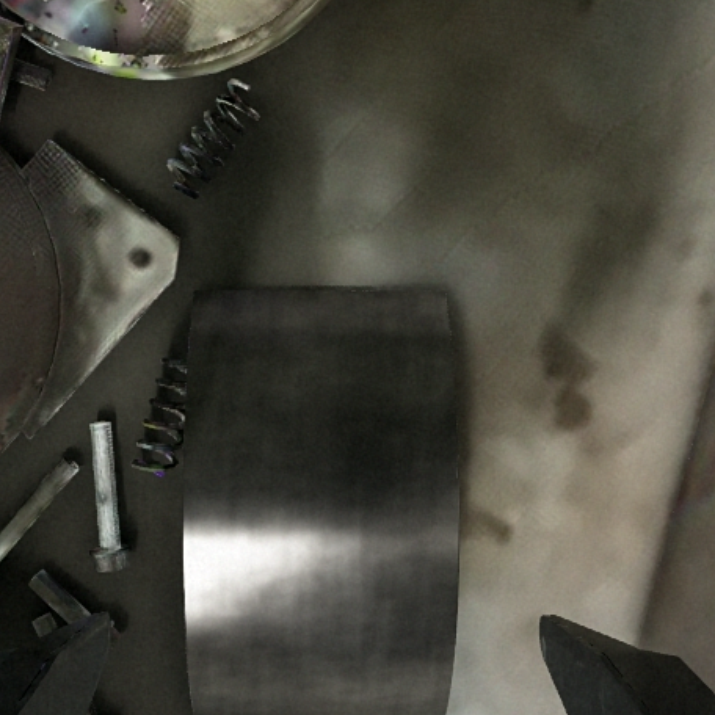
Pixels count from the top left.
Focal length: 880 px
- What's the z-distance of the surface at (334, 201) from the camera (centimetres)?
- Approximately 22.0 cm.
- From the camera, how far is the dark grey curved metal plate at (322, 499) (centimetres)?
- Approximately 20.2 cm.
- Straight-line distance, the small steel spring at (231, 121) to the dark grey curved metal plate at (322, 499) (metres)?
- Approximately 0.091 m.
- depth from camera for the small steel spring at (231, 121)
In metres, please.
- Approximately 0.206 m.
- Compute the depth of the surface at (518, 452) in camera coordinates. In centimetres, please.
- Approximately 23.0 cm.
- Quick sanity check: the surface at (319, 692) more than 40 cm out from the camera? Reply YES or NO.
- NO.
